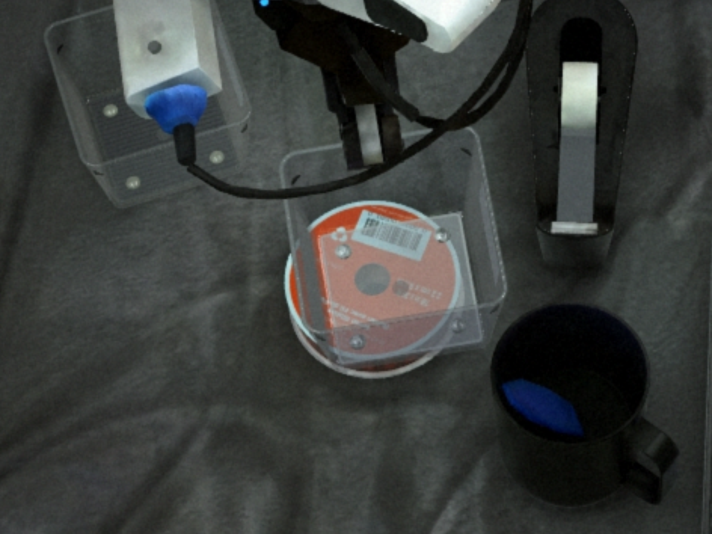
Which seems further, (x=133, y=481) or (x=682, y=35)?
(x=682, y=35)

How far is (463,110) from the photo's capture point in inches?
46.23

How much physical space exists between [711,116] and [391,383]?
9.89 inches

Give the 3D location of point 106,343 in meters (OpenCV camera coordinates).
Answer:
(-0.142, 0.043, 1.509)

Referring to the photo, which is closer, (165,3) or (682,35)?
(165,3)

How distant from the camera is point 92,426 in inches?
58.46

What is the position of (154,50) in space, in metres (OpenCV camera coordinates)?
(-0.086, -0.092, 1.128)

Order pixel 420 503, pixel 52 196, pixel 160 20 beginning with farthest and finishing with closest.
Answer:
pixel 52 196, pixel 420 503, pixel 160 20

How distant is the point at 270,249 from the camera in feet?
5.020

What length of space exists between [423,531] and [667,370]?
16.7cm

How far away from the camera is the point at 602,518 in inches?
56.81

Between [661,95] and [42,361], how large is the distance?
0.394m

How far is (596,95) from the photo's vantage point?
1.488 m

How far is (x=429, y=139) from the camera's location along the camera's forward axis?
3.788 ft

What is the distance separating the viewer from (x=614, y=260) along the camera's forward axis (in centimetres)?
150.5

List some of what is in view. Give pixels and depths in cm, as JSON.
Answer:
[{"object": "black tape dispenser", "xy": [581, 24], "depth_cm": 151.8}, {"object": "black mug", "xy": [593, 361], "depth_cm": 143.7}]

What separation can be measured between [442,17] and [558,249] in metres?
0.391

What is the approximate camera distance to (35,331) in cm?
151.6
